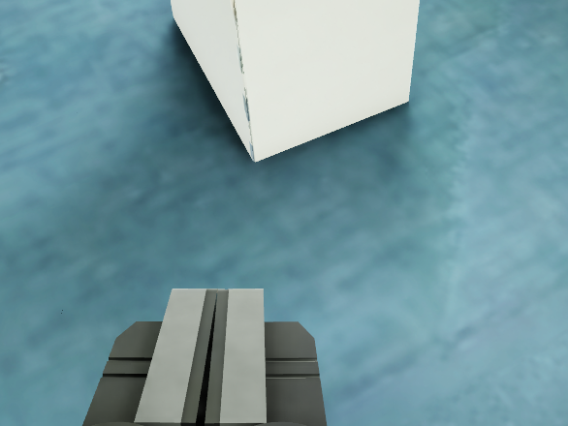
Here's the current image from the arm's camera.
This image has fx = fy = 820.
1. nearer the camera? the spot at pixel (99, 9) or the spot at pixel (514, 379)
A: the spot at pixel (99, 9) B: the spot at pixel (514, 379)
B: the spot at pixel (514, 379)
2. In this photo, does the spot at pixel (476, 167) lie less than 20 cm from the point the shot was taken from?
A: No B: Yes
A: No
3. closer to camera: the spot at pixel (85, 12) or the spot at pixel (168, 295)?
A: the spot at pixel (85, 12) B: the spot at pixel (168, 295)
B: the spot at pixel (168, 295)
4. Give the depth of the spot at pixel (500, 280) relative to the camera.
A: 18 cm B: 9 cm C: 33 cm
C: 33 cm
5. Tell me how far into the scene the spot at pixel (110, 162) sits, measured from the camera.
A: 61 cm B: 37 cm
B: 37 cm
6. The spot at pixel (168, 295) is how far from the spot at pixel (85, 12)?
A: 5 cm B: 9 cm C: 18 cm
C: 18 cm
